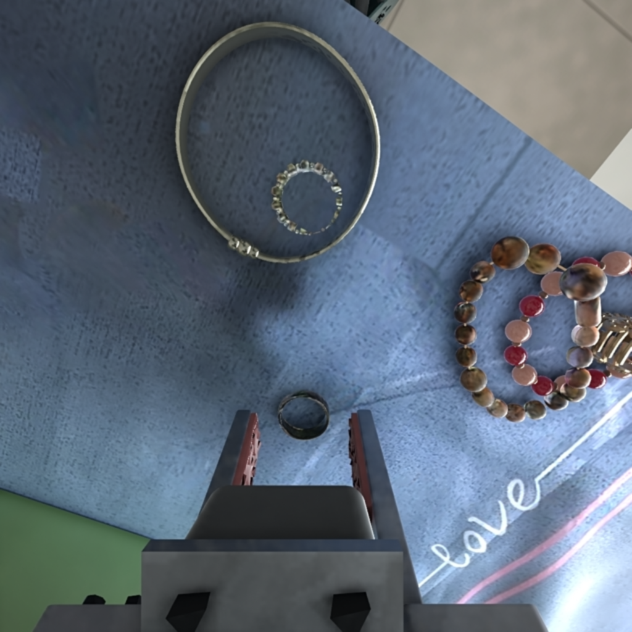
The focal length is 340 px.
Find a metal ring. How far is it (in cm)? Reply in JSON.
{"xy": [286, 427], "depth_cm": 14.2}
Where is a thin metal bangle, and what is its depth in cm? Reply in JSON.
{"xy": [255, 30], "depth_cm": 8.6}
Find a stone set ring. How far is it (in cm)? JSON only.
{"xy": [292, 171], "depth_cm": 10.3}
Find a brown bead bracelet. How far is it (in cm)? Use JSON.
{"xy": [585, 284], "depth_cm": 10.3}
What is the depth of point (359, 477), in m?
0.103
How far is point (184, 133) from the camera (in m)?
0.098
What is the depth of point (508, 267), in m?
0.108
